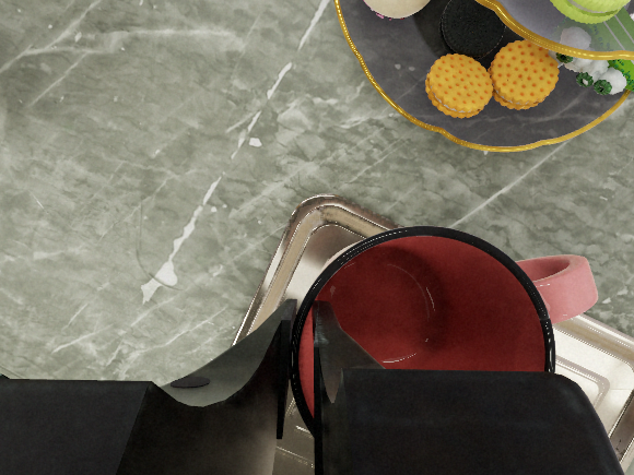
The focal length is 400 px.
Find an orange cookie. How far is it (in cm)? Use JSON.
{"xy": [460, 83], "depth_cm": 28.3}
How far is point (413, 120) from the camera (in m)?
0.277
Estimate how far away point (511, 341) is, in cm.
15.7
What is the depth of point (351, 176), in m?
0.314
